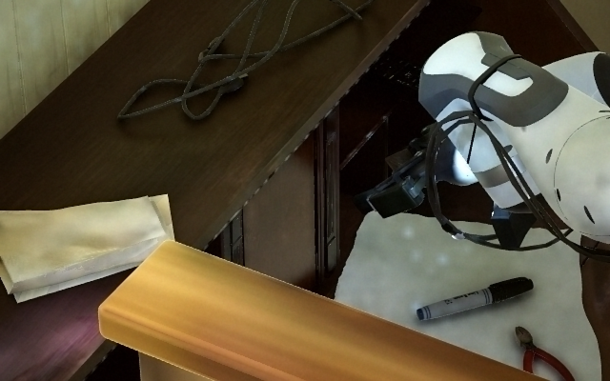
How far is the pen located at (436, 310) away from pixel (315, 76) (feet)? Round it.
1
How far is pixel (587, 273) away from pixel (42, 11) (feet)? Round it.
2
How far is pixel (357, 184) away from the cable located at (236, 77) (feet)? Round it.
1
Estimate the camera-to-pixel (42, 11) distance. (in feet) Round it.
9
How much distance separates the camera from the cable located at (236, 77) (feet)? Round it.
8
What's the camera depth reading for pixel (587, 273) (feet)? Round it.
9
